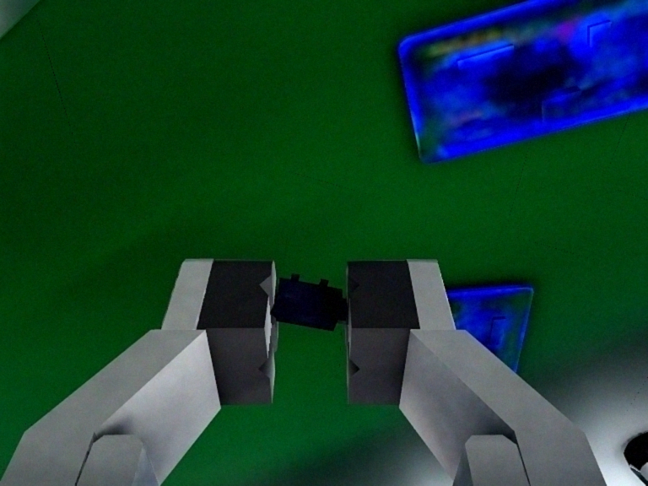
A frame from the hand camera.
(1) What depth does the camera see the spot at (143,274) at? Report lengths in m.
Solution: Looking through the camera, the spot at (143,274) is about 0.145 m away.
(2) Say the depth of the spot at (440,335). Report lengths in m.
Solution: Seen from the camera, the spot at (440,335) lies at a depth of 0.073 m.
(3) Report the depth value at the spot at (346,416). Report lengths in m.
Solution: Seen from the camera, the spot at (346,416) lies at a depth of 0.189 m.
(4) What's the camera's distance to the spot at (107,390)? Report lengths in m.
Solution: The depth of the spot at (107,390) is 0.065 m.
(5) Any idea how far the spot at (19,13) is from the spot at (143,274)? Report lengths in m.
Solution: The Euclidean distance from the spot at (19,13) to the spot at (143,274) measures 0.069 m.
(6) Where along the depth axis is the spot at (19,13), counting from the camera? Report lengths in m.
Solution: From where the picture was taken, the spot at (19,13) is about 0.100 m away.
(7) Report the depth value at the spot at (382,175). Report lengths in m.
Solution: The spot at (382,175) lies at roughly 0.128 m from the camera.
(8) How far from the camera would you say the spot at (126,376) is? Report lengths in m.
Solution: The spot at (126,376) is at a depth of 0.067 m.
